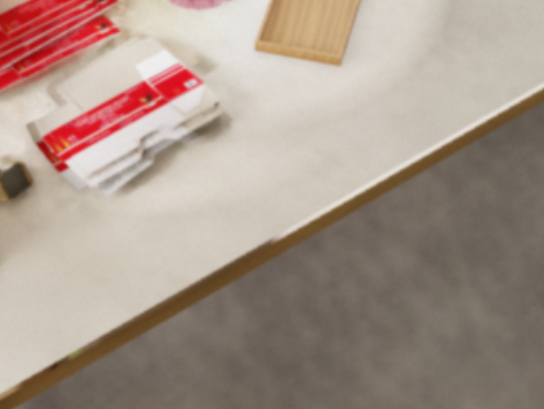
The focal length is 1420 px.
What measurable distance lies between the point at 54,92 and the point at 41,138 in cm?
12.4

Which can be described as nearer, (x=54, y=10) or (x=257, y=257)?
(x=257, y=257)

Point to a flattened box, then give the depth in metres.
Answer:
[129,92], 2.967 metres

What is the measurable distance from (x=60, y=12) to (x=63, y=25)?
0.034 m

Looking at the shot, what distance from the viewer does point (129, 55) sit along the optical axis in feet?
10.001

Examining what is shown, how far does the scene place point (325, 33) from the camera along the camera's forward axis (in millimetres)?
3110

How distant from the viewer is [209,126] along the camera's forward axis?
115.84 inches

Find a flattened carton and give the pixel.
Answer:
(39, 59)

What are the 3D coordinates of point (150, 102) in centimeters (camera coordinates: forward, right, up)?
(294.1, -24.8, 20.8)

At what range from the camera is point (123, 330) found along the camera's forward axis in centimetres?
275.1

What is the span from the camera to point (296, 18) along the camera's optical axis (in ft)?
10.295

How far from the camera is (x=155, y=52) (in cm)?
304.9

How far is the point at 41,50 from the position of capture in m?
3.085

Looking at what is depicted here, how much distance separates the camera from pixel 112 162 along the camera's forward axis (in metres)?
2.846

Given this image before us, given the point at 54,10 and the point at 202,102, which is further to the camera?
the point at 54,10

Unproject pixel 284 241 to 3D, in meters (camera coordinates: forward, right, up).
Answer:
(2.882, 0.026, -0.075)

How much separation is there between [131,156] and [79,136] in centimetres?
11.8

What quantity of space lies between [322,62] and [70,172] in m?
0.592
